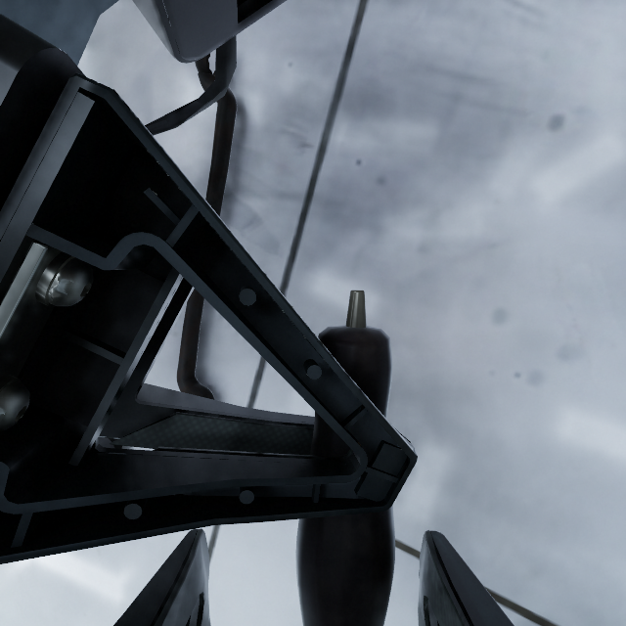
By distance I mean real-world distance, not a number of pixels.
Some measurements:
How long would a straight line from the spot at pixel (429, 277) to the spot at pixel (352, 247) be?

Measured point to point, the spot at pixel (429, 277) and the spot at pixel (352, 247) are 1.7 inches apart.

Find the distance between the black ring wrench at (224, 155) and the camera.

Seen from the camera, the black ring wrench at (224, 155) lies at a depth of 8.7 inches.

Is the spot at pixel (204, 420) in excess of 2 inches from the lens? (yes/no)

yes

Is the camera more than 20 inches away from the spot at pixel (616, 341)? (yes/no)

no

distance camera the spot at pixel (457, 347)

The photo places the spot at pixel (457, 347) at a depth of 7.8 inches.

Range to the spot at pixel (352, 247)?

The camera is separated from the spot at pixel (352, 247) by 8.4 inches.

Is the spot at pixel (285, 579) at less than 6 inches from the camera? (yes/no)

no

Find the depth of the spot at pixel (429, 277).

The spot at pixel (429, 277) is at a depth of 7.9 inches.

